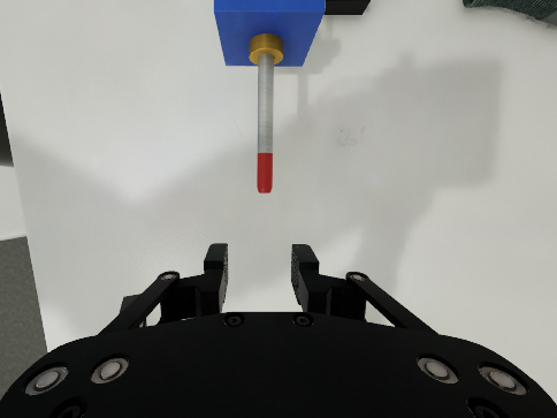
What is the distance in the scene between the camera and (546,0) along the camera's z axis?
0.715 ft

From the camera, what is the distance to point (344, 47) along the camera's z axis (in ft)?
0.73

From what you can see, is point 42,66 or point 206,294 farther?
point 42,66

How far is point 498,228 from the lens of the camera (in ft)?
0.82

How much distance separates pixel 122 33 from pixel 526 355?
0.46 m

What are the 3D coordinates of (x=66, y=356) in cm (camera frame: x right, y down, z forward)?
(-4.2, 2.8, 4.6)

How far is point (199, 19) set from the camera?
207mm

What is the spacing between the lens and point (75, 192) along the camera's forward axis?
0.669 feet

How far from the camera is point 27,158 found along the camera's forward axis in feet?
0.65

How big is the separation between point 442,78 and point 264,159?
0.694 feet

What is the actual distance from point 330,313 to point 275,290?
145mm

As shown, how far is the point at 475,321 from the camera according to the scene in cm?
25.3

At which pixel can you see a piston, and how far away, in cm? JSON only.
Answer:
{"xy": [262, 164], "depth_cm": 12.2}

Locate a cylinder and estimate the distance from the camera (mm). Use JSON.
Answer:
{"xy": [279, 16], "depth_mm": 101}

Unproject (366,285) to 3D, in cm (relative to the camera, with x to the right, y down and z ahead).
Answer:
(2.7, 2.4, 8.6)

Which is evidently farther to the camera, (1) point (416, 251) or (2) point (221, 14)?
(1) point (416, 251)

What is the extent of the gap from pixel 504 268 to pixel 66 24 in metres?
0.45

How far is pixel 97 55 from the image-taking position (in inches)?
7.81
